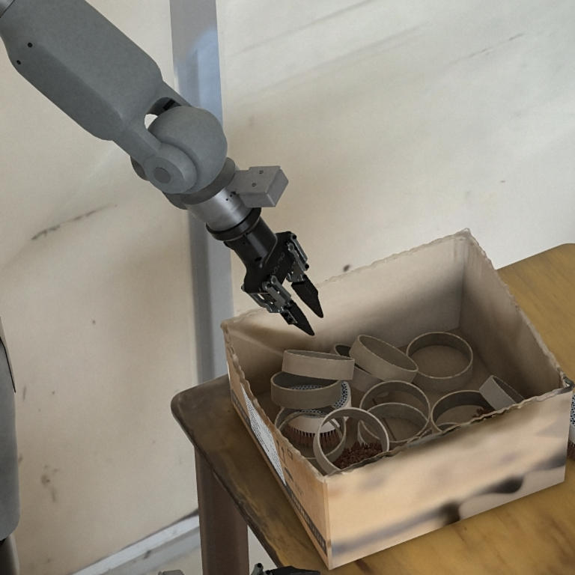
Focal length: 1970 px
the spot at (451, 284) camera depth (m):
2.6
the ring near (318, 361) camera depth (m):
2.5
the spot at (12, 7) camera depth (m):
2.1
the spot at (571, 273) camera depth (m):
2.8
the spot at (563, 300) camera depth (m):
2.7
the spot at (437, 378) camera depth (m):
2.6
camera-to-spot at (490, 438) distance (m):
2.3
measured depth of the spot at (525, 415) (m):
2.3
